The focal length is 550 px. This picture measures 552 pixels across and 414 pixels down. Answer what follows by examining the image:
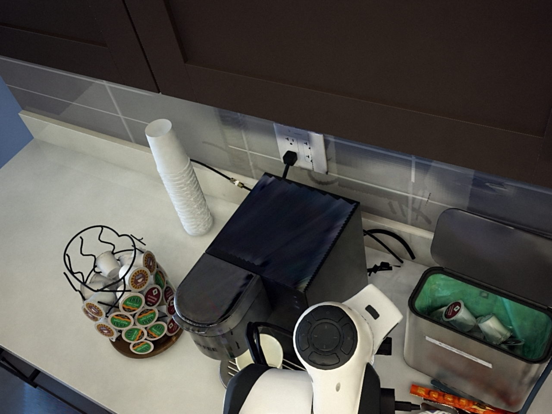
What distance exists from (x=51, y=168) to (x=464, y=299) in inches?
50.77

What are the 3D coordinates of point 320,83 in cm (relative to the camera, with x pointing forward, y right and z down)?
(58.0, 4.7, -13.0)

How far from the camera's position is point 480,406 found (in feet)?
3.307

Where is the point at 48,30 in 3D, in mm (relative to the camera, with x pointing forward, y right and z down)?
(760, -316, -245)

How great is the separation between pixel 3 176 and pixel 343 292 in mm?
1211

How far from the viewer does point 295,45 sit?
55.8 centimetres

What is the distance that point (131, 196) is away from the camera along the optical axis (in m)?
1.565

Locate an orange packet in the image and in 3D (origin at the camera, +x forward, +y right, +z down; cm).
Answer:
(443,396), at (103.1, 31.5, 35.6)

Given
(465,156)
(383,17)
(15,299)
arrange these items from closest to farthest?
(383,17) → (465,156) → (15,299)

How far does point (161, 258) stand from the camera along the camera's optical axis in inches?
55.02

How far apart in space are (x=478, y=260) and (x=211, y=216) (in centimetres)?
70.8

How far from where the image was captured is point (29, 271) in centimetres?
144.1

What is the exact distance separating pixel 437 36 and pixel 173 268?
3.370ft

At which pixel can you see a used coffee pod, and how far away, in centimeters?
[497, 330], 95.8 centimeters

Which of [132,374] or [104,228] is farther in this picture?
[104,228]

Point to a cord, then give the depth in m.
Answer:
[386, 232], 1.185 m

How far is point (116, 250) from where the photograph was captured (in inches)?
56.69

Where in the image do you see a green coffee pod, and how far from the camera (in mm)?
(134, 303), 1065 mm

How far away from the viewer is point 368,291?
29.36 inches

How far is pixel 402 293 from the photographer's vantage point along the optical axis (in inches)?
48.03

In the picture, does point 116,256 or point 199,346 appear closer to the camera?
point 199,346
